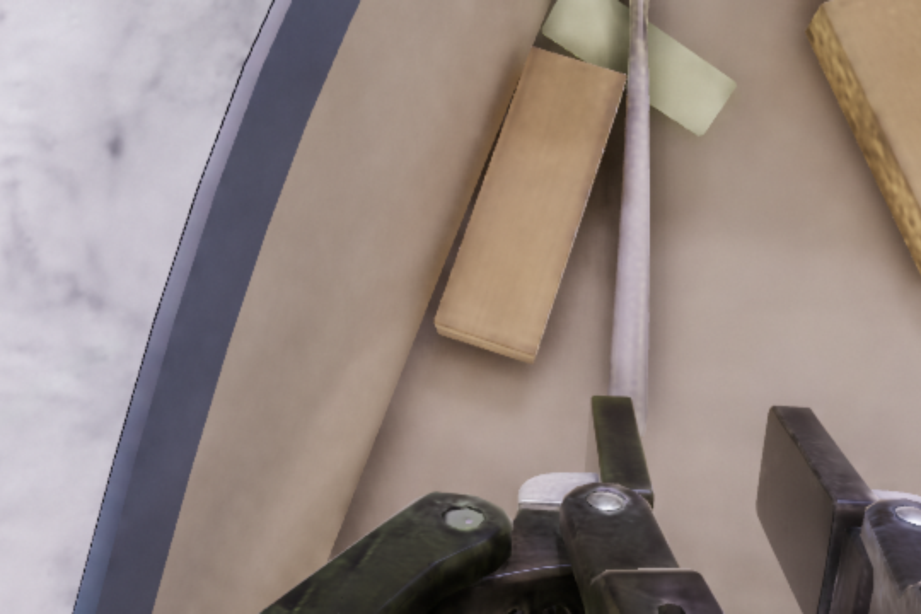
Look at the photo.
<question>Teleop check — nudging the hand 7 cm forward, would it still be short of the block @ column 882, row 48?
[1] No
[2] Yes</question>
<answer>[2] Yes</answer>
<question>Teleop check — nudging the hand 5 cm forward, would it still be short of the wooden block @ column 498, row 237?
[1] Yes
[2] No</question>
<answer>[1] Yes</answer>
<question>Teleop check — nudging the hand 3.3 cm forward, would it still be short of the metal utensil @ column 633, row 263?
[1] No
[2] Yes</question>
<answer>[2] Yes</answer>
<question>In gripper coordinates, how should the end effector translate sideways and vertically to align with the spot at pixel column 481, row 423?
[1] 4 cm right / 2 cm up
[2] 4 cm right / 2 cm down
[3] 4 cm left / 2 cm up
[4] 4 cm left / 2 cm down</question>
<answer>[4] 4 cm left / 2 cm down</answer>
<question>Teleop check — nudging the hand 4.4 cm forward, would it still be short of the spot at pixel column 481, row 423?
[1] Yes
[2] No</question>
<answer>[1] Yes</answer>
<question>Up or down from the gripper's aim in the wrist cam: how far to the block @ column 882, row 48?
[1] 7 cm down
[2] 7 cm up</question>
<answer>[2] 7 cm up</answer>
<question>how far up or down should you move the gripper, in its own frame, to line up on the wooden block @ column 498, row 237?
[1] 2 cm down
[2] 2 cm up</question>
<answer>[2] 2 cm up</answer>
